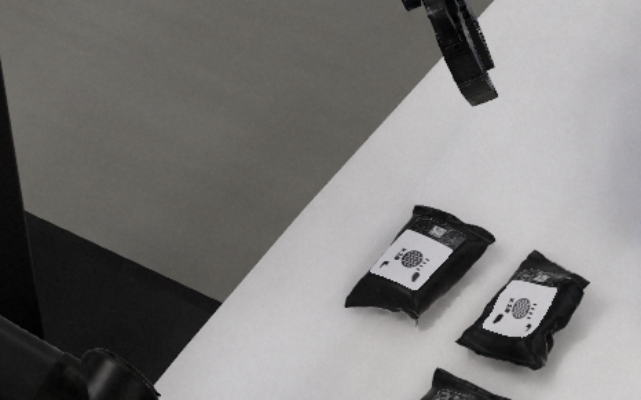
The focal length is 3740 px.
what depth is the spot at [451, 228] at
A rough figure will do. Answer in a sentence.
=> Its depth is about 12 feet.
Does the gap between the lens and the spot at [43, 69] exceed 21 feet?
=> no
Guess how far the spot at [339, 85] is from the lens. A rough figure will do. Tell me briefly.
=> 16 feet.
